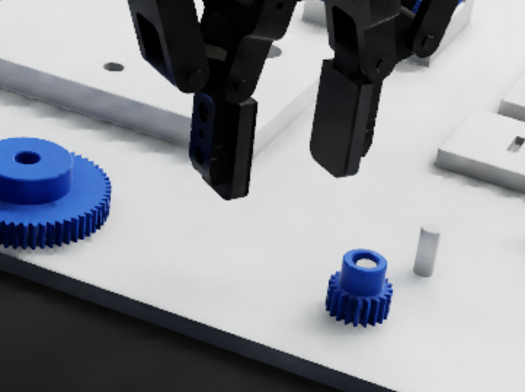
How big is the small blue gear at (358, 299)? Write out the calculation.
Real size ≈ 2.7 cm
Edges: (354, 326), (366, 250)
Size in the image = √((366 − 354)² + (326 − 250)²) = 77 px
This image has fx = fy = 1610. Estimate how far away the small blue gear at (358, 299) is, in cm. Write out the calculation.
Depth = focal length × real size / size in the image = 1610 × 2.7 / 77 = 56.5 cm
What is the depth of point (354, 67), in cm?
54.6
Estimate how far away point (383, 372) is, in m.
0.534
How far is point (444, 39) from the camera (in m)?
0.779
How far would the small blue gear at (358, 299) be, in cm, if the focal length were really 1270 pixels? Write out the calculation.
Depth = focal length × real size / size in the image = 1270 × 2.7 / 77 = 44.5 cm
